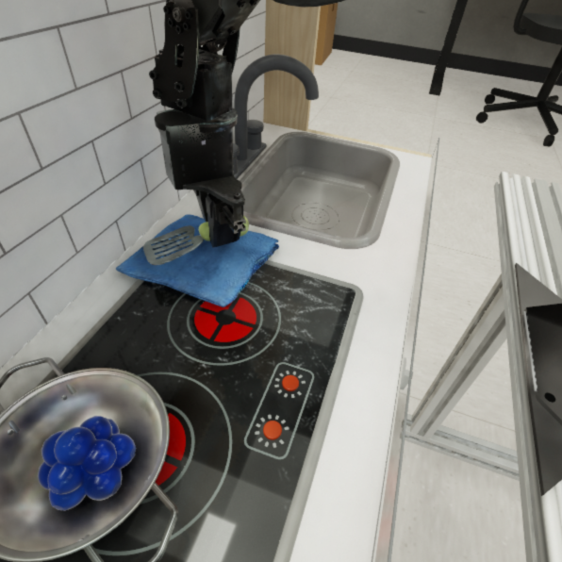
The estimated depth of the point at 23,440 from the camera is 22.1 centimeters.
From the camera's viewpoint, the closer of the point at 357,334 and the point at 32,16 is the point at 32,16.
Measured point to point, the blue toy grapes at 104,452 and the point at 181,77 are 22.4 centimeters apart.
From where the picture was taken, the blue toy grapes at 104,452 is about 20.1 centimeters away.
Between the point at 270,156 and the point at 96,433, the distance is 40.8 centimeters.
